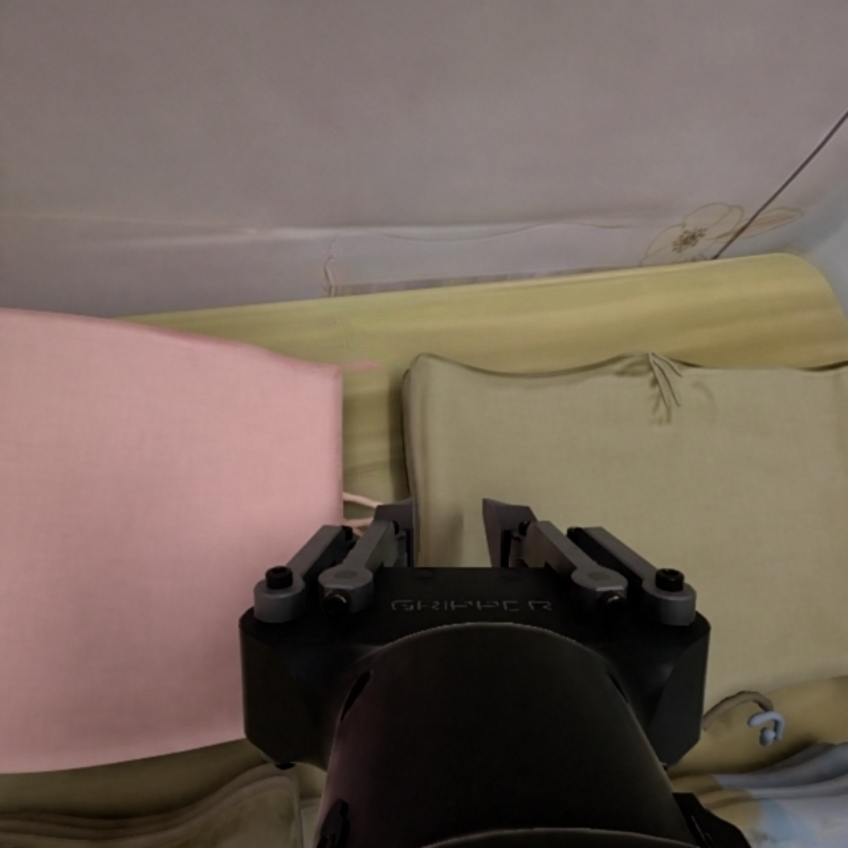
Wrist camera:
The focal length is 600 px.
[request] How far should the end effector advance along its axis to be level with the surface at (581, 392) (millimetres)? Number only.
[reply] 61
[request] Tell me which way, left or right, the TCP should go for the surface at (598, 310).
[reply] right
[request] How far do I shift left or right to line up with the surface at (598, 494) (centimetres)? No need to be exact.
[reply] right: 7
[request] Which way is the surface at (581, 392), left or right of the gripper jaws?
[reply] right
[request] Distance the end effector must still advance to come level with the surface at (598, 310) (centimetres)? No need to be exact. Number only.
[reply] 13
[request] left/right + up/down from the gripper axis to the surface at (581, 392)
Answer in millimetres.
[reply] right: 67, up: 36
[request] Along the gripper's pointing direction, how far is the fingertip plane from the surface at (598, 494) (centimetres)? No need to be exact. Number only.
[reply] 4
